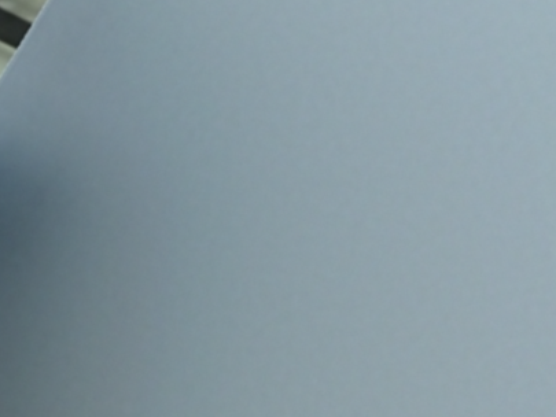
How far are point 55,244 and point 133,177 from each other (centimetres)?
=> Approximately 3.0 cm.
i need the depth for point 55,244
Give it in centimetres.
=> 45.2 cm from the camera.
what is distance of point 210,118 to the camera
Give it in centimetres.
=> Close to 46.9 cm.
Please give distance of point 210,118 from point 371,126. Give it in centimetres.
=> Best guess: 4.8 cm.
If I'm looking through this camera, how far away is point 133,177 (centimetres)?
=> The camera is 46.1 cm from point 133,177.
How far back from the lens is point 371,126 (centimetres)?
=> The camera is 47.1 cm from point 371,126.
